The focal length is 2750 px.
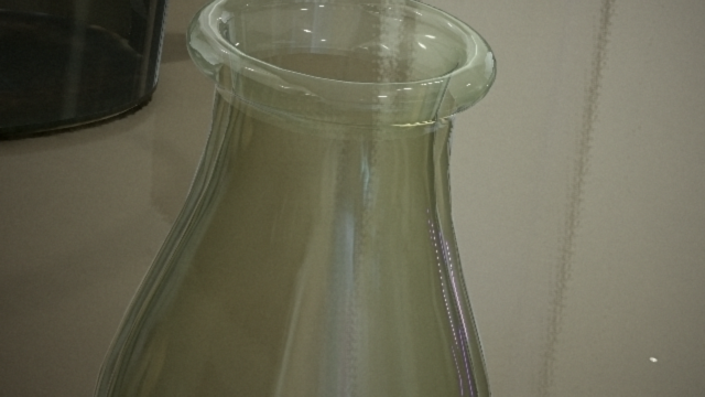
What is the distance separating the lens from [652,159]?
899 millimetres

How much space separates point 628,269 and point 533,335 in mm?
60

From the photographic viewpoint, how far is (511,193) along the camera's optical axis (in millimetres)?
859

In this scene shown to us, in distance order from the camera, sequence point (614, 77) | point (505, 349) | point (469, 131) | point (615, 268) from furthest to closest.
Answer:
point (614, 77), point (469, 131), point (615, 268), point (505, 349)

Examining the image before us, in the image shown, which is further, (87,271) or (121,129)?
(121,129)

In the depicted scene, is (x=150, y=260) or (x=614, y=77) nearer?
(x=150, y=260)

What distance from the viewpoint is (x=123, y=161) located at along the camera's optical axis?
33.25 inches

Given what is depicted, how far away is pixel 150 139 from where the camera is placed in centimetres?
86.3

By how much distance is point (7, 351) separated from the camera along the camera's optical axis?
72.2 cm

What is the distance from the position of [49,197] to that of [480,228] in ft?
0.43

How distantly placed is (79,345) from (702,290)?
19.3 cm

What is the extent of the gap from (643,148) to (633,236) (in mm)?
73

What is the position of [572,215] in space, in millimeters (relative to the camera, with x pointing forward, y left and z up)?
(849, -68, -5)

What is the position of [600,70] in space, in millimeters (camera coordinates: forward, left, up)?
(968, -87, 45)

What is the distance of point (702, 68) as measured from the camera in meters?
0.98

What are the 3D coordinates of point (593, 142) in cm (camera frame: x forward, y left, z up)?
(90.5, -7.9, 1.8)

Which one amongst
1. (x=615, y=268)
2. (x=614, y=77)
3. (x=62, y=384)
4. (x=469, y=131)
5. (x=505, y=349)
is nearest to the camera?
(x=62, y=384)

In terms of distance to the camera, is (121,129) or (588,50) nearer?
(121,129)

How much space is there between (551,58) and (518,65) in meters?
0.02

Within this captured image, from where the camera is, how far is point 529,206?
2.792ft

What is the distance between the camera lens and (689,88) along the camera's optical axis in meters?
0.96

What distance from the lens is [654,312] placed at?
792 millimetres

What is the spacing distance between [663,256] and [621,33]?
0.19 metres
